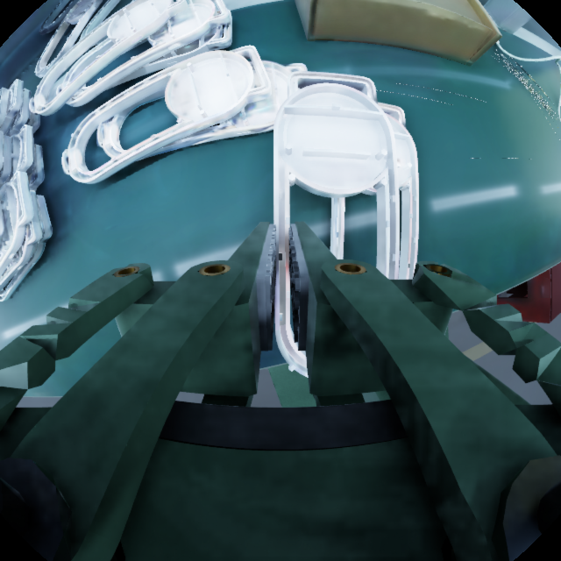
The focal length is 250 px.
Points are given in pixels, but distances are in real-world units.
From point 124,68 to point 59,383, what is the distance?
1.109 feet

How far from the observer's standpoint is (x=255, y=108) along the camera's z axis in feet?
0.497

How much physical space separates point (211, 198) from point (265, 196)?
39 mm

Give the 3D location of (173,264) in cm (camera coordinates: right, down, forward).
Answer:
(-8.1, -1.2, 17.7)

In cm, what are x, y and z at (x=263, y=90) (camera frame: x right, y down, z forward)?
(-1.1, -12.2, 12.9)

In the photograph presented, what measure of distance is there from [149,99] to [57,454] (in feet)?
0.763

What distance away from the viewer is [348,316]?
0.034m

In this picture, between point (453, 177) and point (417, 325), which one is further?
point (453, 177)

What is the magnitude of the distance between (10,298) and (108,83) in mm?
281

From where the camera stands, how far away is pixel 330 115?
0.368 feet

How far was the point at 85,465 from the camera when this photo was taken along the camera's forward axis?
0.010m

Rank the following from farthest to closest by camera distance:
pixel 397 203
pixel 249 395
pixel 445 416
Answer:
1. pixel 397 203
2. pixel 249 395
3. pixel 445 416

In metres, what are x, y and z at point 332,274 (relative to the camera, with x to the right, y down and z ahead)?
(0.009, -0.001, 0.043)

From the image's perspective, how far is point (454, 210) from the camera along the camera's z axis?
167 millimetres

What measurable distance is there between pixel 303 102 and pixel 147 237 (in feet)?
0.476

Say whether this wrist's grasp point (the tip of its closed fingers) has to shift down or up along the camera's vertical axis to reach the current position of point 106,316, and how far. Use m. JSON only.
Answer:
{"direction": "down", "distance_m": 0.022}

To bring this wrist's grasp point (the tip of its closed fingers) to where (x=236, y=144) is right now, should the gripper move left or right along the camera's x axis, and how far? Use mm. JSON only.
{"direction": "left", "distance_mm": 33}

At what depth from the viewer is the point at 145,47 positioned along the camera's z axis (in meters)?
0.142

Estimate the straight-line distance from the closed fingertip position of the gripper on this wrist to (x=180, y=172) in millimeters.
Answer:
109

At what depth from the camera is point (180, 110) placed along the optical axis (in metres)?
0.138

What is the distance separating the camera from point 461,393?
1.7 centimetres

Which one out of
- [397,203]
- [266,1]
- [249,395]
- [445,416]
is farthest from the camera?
[266,1]

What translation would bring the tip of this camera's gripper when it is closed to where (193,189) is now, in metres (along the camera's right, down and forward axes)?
(-0.065, -0.050, 0.048)

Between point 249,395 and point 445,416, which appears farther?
point 249,395

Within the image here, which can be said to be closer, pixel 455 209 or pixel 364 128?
pixel 364 128

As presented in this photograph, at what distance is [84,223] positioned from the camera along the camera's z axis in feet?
0.563

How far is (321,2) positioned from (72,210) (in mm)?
269
